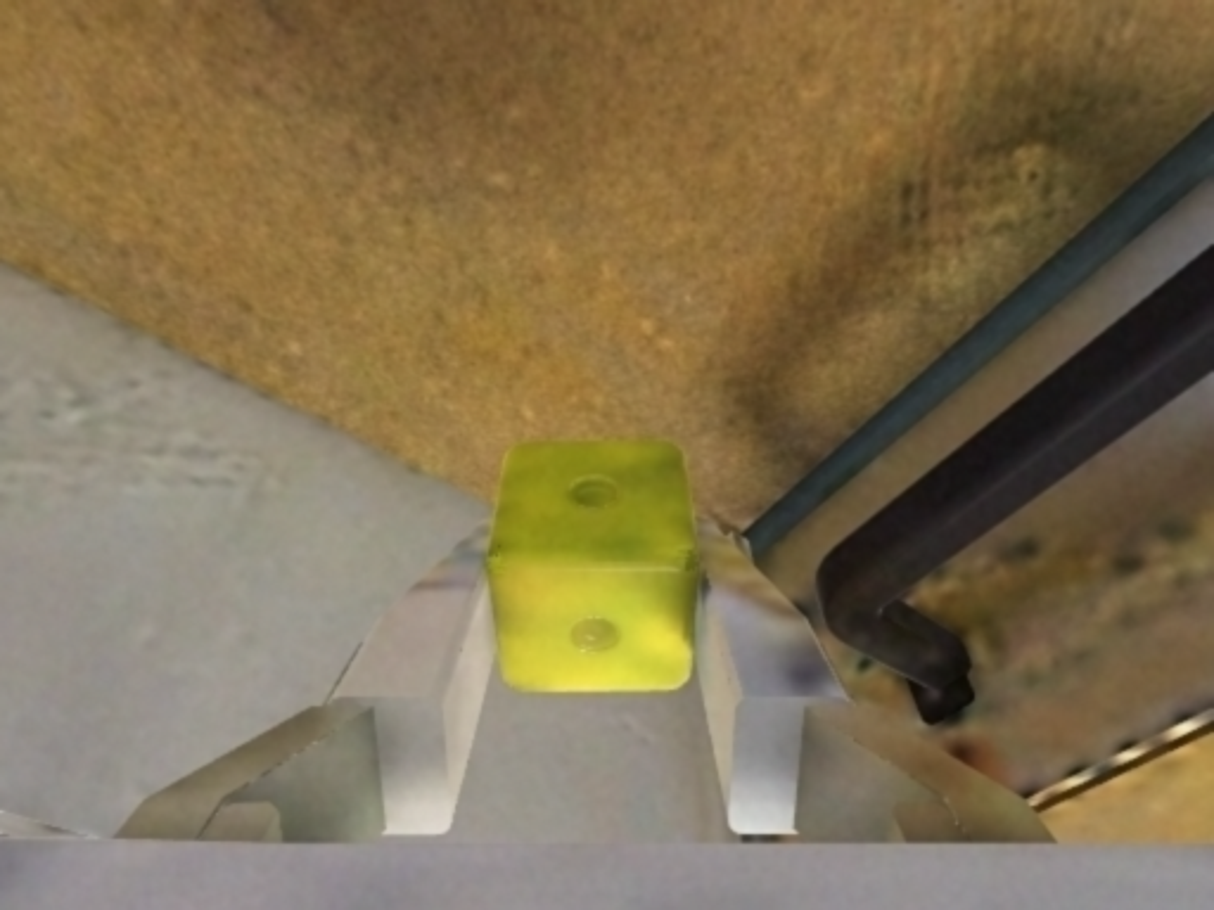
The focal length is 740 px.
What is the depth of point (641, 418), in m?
0.419
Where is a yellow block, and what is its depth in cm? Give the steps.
Position in the image: (558, 607)
Edge pixels: (592, 440), (592, 691)
Apparent size = 691 - 440 = 251 px
Real size ~ 4.6 cm
Distance = focal length * real size / apparent size = 740 * 4.6 / 251 = 13.6 cm
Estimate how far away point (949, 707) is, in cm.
31.1
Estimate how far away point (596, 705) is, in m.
0.399
